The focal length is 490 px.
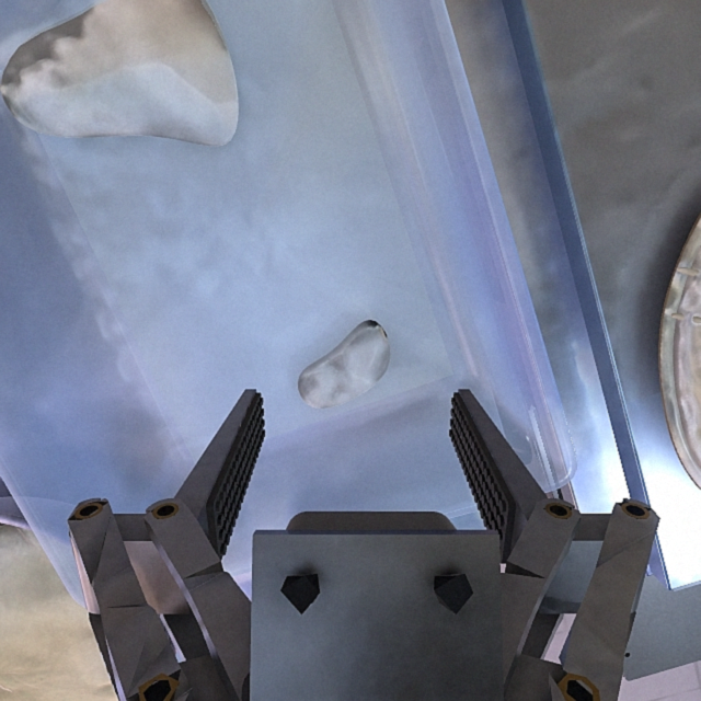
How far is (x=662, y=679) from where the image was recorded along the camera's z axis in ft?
4.343

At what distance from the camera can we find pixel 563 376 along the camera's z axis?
1.085 feet

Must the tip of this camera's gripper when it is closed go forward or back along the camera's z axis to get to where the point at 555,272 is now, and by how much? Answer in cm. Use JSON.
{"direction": "forward", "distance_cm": 10.6}

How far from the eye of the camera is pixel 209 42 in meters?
0.323

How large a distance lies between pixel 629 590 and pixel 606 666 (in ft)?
0.069

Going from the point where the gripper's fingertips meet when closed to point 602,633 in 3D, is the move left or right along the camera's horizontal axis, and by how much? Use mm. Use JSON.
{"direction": "right", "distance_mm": 42}

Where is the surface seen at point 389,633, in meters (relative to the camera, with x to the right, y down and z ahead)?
(0.004, 0.030, 0.053)

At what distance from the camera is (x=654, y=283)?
29.1 cm

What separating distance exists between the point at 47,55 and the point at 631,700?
1815 mm

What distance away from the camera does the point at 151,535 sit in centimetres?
11.2

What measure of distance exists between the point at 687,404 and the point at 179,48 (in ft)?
1.270

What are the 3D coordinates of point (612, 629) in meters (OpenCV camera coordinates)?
(0.047, 0.050, 0.088)

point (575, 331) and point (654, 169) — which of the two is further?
point (575, 331)

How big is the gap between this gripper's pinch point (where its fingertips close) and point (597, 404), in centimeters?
21.0

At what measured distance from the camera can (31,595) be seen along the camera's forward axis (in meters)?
0.353

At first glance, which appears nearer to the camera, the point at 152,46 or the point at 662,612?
the point at 152,46

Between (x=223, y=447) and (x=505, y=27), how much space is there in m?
0.283

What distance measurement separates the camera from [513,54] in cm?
28.5

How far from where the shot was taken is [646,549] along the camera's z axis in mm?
106

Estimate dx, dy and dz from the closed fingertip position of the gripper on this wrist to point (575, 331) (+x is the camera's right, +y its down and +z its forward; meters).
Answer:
(0.146, -0.036, 0.115)

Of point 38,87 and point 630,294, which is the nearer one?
point 630,294

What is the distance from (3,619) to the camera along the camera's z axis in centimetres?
35.6

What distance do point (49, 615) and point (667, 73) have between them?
52.7 cm

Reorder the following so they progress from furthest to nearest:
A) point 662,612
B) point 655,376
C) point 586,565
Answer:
point 662,612 → point 655,376 → point 586,565

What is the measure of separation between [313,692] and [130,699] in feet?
0.136

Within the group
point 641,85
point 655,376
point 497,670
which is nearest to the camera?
point 497,670

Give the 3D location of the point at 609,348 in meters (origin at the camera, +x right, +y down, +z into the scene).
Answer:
(0.159, -0.001, 0.301)
